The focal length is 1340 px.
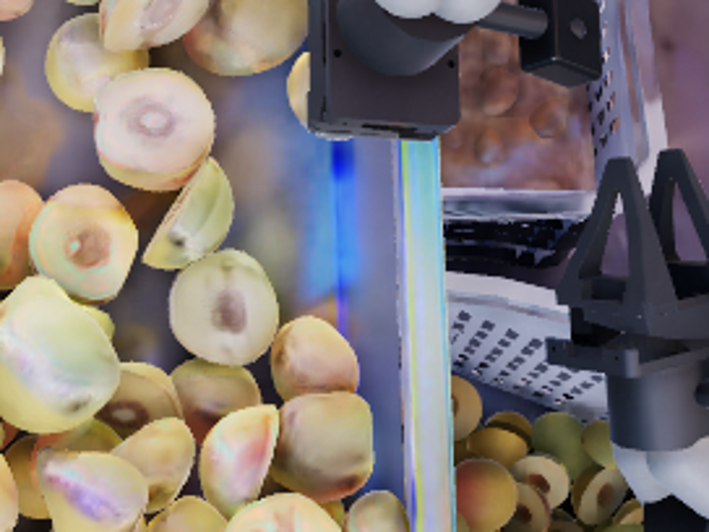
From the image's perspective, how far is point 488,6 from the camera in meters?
0.589

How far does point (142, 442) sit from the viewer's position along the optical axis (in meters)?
0.657

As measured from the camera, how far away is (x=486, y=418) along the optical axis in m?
1.115

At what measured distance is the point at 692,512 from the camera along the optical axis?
699 millimetres

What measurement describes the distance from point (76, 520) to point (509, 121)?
508 millimetres

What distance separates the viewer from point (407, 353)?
67.9 centimetres

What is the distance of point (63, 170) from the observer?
0.743 m

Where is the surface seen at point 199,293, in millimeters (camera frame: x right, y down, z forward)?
(-81, 14, 698)

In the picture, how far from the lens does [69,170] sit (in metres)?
0.743

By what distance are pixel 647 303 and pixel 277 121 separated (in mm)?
233

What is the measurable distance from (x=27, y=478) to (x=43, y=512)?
2.1cm

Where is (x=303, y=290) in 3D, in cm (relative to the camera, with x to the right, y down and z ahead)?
(-2.8, 1.4, 73.4)

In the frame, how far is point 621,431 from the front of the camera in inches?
27.09

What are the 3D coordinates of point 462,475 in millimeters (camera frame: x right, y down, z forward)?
(80, 156, 997)

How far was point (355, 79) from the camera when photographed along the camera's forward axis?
628mm
